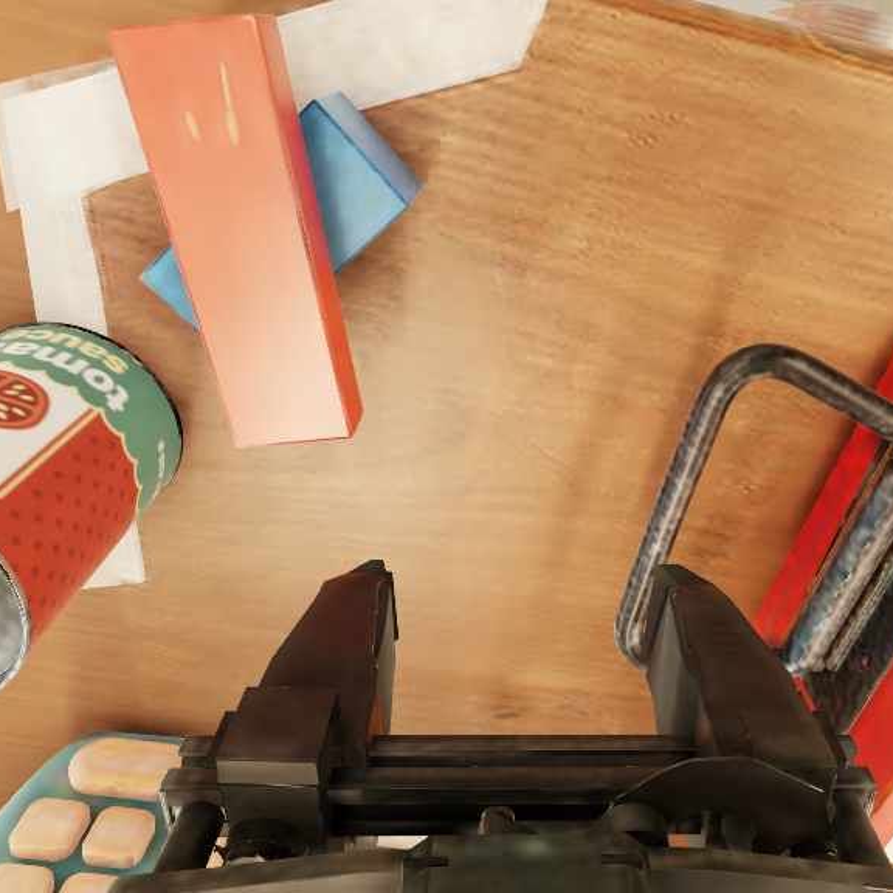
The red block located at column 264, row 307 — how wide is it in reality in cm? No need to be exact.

3

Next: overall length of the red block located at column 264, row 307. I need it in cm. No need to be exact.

9

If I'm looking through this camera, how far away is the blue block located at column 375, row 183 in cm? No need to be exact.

17

